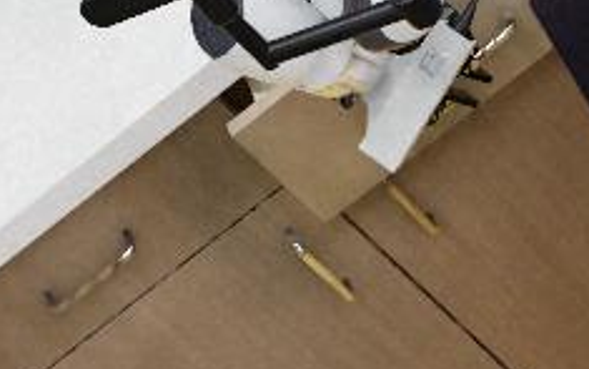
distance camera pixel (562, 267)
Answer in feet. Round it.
roughly 9 ft

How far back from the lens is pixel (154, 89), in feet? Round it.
roughly 8 ft

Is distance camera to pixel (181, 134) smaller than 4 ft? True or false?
false

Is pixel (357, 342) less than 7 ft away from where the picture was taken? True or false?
false

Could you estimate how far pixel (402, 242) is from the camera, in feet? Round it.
roughly 9 ft

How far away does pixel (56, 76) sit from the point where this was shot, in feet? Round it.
roughly 9 ft

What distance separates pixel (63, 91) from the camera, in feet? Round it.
roughly 8 ft

